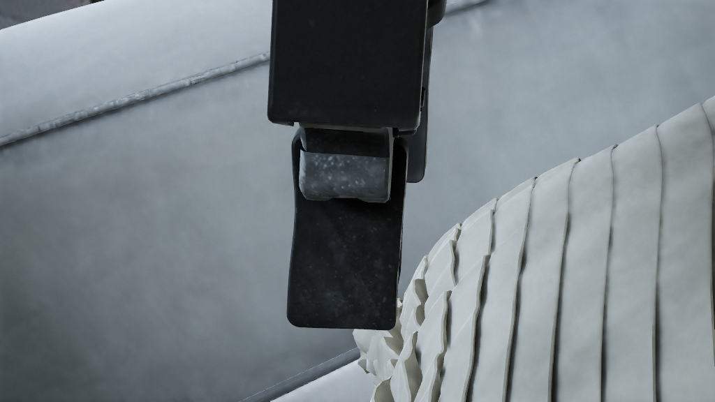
What depth does the camera see point (126, 366) at? (in millimetres) Tell me briefly. Answer: The distance between the lens and point (126, 366) is 1077 millimeters.
Can you tell if point (79, 374) is closer to the camera than point (596, 283)? Answer: no
Along the viewing direction, how far away is point (139, 45)? (in millimetres) Tell me briefly. Answer: The z-distance from the camera to point (139, 45) is 1127 millimeters.
Estimate how far point (126, 366) lies from point (139, 45) in the physical scene. (in millimetres) Tell me briefly. Answer: Measured point to point, point (139, 45) and point (126, 366) are 141 millimeters apart.
Tell me the distance from the viewpoint to point (17, 395). (in millimetres) Tell me briefly. Answer: Point (17, 395) is at a depth of 1070 millimeters.
How much distance separates the camera from point (211, 142)? (in millimetres) Tell me briefly. Answer: The distance from the camera to point (211, 142) is 1068 millimeters.
distance camera point (172, 101)
(in millimetres) Tell me briefly. Answer: Point (172, 101) lies at roughly 1069 millimeters from the camera.
